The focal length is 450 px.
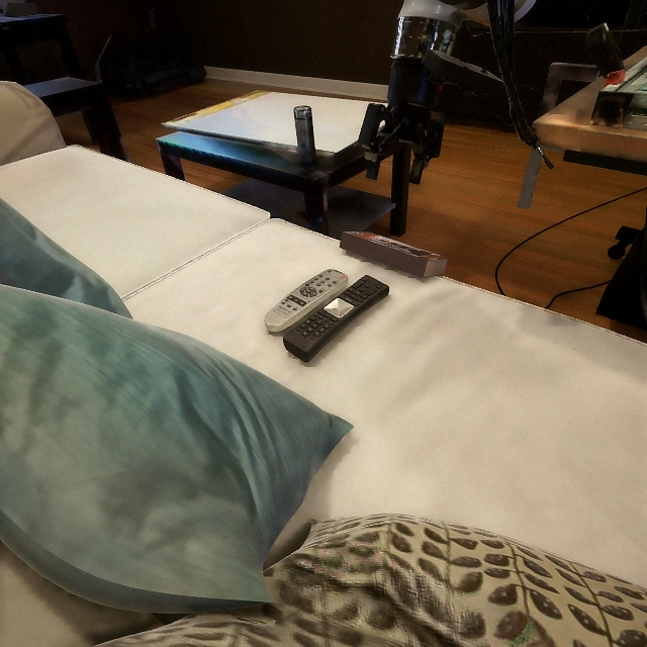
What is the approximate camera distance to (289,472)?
36.8 centimetres

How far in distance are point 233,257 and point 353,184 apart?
5.352 feet

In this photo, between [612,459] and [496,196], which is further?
[496,196]

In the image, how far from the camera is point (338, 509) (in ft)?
1.481

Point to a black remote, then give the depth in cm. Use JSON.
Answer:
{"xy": [365, 296], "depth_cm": 65.7}

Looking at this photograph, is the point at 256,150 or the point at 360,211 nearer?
the point at 256,150

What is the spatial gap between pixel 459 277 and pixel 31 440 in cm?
152.6

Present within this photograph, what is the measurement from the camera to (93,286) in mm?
613

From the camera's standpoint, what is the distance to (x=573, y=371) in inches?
21.87

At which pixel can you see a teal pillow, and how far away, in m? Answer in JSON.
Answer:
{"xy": [143, 517], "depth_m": 0.240}

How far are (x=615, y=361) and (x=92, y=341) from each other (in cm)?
58.9

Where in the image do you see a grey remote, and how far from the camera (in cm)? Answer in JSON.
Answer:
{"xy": [306, 291], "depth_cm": 68.5}

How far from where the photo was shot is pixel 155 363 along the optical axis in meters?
0.348

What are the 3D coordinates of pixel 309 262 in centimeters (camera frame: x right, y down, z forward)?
(-2.4, -10.8, 78.8)

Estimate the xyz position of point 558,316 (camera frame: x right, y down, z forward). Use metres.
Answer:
(0.351, -0.010, 0.667)

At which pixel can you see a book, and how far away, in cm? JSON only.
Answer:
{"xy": [399, 252], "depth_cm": 74.4}

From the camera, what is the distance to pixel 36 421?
0.260 m

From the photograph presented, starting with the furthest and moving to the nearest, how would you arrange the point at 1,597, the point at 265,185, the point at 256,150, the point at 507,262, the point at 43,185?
the point at 265,185, the point at 507,262, the point at 256,150, the point at 43,185, the point at 1,597

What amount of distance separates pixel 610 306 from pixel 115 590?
4.267 feet

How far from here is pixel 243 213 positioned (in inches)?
39.63

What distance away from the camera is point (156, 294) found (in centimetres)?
77.3
